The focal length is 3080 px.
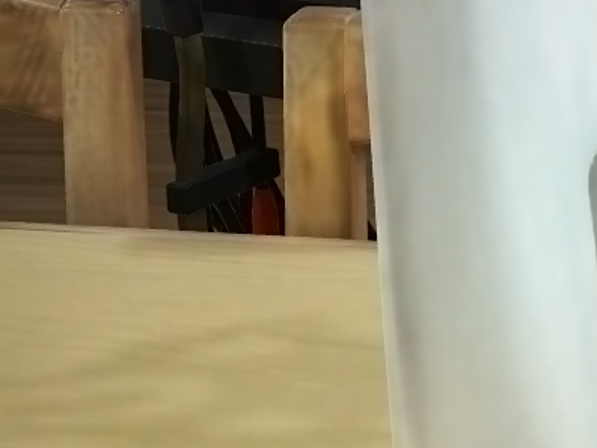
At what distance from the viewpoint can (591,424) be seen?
3.308 feet

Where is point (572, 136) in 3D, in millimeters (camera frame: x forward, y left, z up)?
(987, -88, 28)

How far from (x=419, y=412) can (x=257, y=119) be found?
31.05 inches

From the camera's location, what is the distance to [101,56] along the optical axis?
5.244ft

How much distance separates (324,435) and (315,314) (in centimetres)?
15.1

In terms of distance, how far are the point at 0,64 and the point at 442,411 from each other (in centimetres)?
66.8

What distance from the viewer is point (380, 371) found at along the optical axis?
1.35 m

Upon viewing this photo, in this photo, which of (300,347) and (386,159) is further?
(300,347)

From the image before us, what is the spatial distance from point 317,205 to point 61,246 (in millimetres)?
130

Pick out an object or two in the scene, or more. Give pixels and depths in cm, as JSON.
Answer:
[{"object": "white paper towel roll", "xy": [546, 227], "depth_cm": 98.9}]

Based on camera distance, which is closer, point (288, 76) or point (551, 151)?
point (551, 151)

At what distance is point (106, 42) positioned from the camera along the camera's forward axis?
1.60 meters

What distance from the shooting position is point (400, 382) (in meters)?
1.03

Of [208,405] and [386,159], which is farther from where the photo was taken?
[208,405]

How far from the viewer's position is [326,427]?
50.91 inches

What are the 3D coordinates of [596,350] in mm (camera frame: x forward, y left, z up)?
(1005, -97, -41)

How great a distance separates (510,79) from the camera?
3.198ft

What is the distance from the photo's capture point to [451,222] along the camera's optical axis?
0.99m
